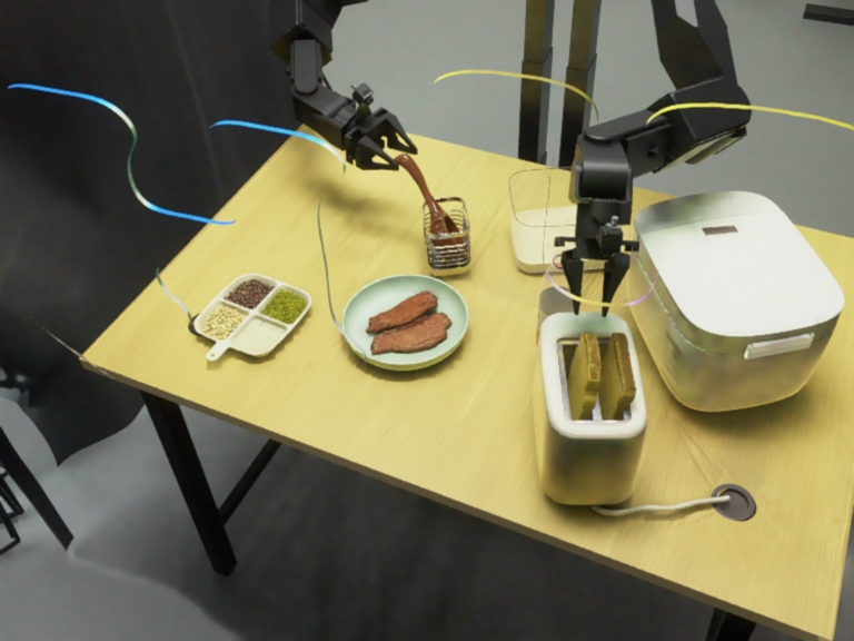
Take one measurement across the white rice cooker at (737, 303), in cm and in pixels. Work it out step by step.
Real size ~ 34.2 cm
Edges: (685, 196), (783, 398)
Size in pixels = sqrt((783 - 685)**2 + (398 - 196)**2) = 225 px
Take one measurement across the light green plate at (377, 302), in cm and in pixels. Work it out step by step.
Real size ~ 20.8 cm
Edges: (341, 322), (468, 322)
Size in pixels = 468 - 341 = 127 px
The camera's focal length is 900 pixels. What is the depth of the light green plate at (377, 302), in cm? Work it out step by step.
Depth = focal length * real size / size in pixels = 900 * 20.8 / 127 = 147.4 cm
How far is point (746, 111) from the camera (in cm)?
133.3
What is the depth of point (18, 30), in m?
1.701
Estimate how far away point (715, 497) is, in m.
1.242
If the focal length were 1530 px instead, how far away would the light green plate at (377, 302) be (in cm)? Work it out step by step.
Depth = focal length * real size / size in pixels = 1530 * 20.8 / 127 = 250.6 cm
